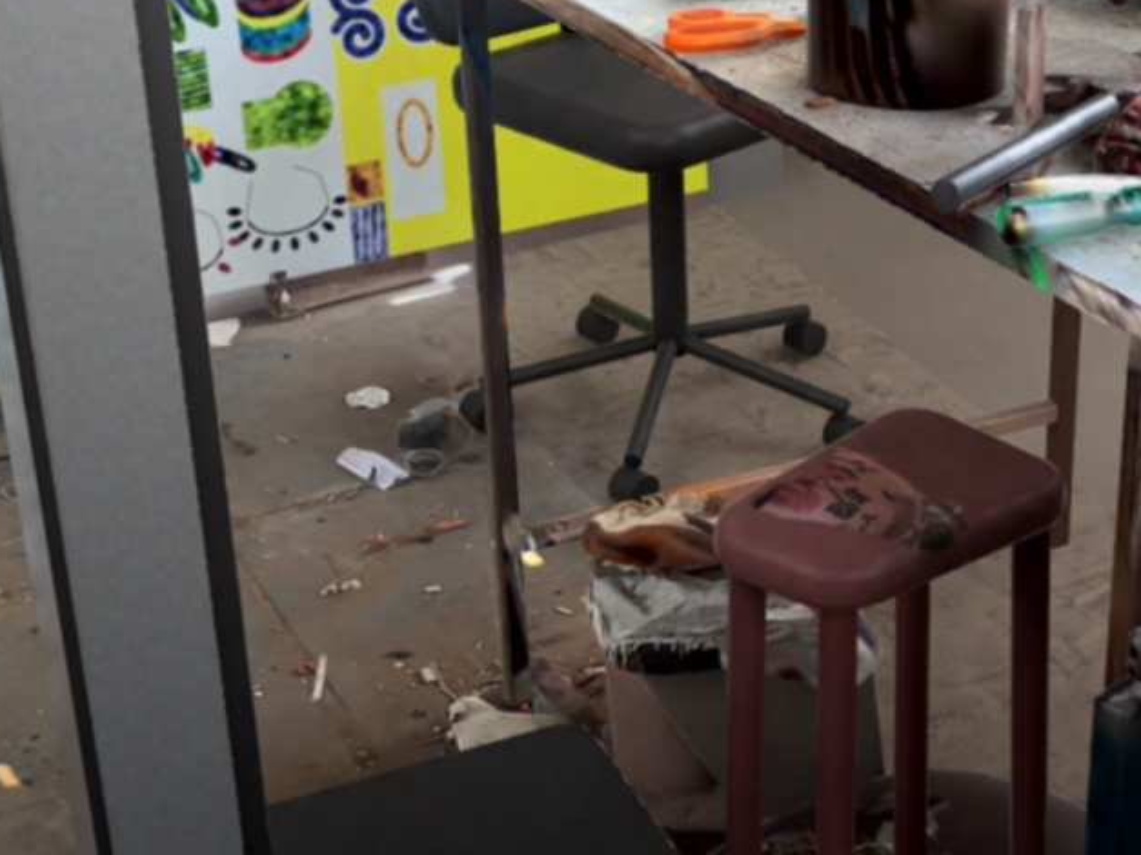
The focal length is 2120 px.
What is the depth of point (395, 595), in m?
2.40
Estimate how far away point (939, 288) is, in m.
3.13
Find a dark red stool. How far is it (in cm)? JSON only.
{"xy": [923, 492], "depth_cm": 148.6}
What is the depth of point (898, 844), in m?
1.75
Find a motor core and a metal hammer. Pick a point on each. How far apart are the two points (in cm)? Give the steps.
Motor core: at (894, 19), depth ≈ 135.0 cm
Metal hammer: at (967, 184), depth ≈ 118.7 cm
Offset across the image ≈ 11.5 cm
Depth offset = 135.0 - 118.7 = 16.3 cm
Straight-line distance = √(offset across the image² + depth offset²) = √(11.5² + 16.3²) = 19.9 cm
